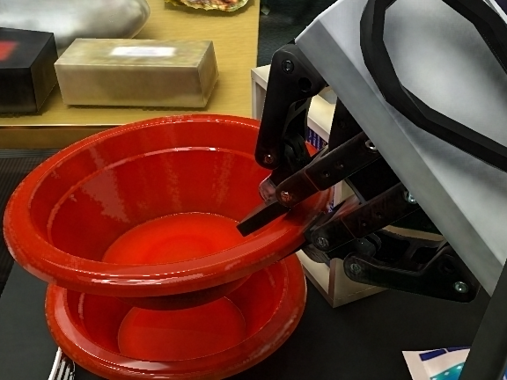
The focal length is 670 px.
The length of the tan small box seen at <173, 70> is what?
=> About 18.1 centimetres.
